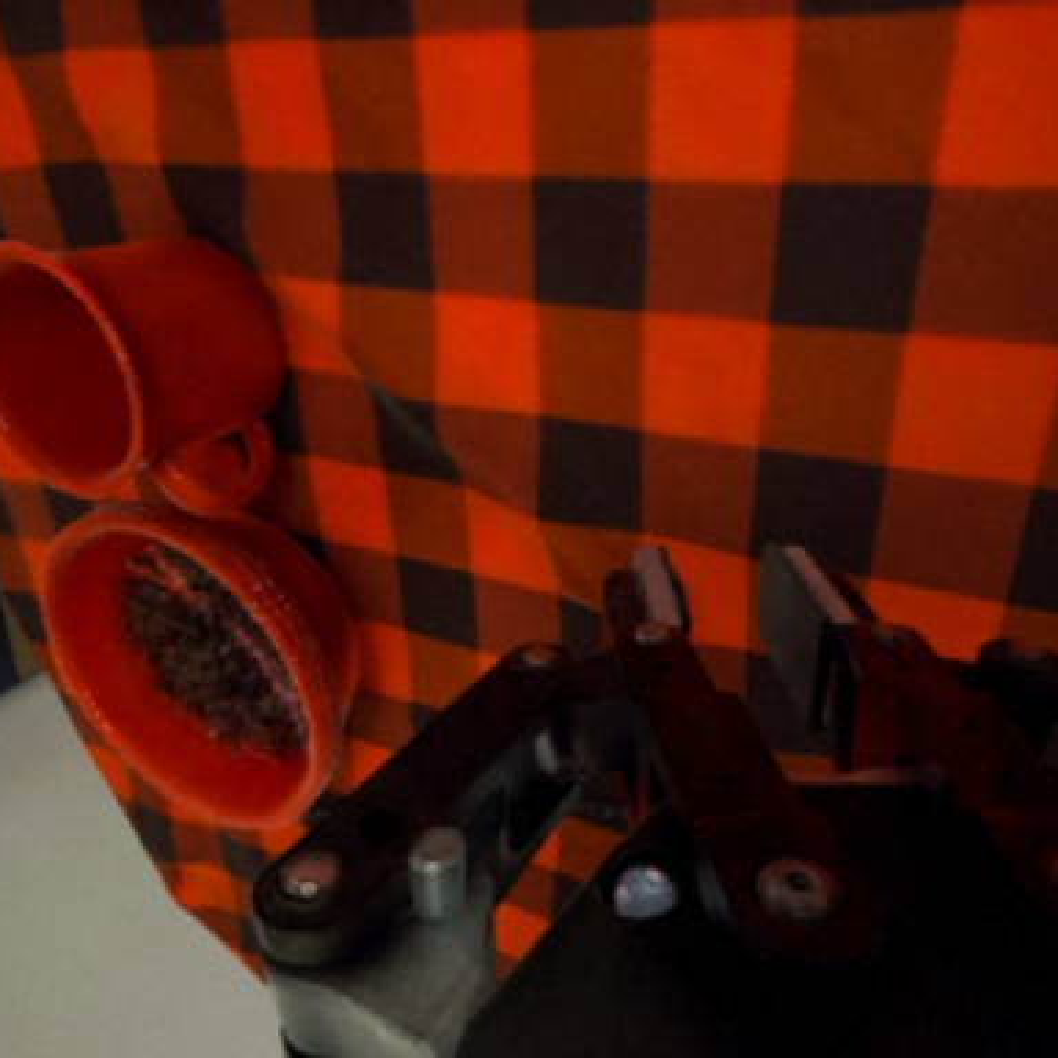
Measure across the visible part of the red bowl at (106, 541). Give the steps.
Actual size ~ 16.0 cm
Edges: (53, 540), (314, 800)
Size in pixels = sqrt((314 - 53)**2 + (800 - 540)**2) = 368 px
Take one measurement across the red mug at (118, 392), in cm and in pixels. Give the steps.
Actual size ~ 9.0 cm
Edges: (118, 245), (118, 493)
Size in pixels = 493 - 245 = 248 px
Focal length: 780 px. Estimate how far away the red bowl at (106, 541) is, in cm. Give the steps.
Depth = focal length * actual size / size in pixels = 780 * 16.0 / 368 = 33.9 cm
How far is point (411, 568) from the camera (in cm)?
35.0
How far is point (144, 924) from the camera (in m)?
0.731
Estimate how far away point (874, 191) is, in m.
0.218
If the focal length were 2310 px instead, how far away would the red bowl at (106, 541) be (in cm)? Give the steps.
Depth = focal length * actual size / size in pixels = 2310 * 16.0 / 368 = 100.4 cm
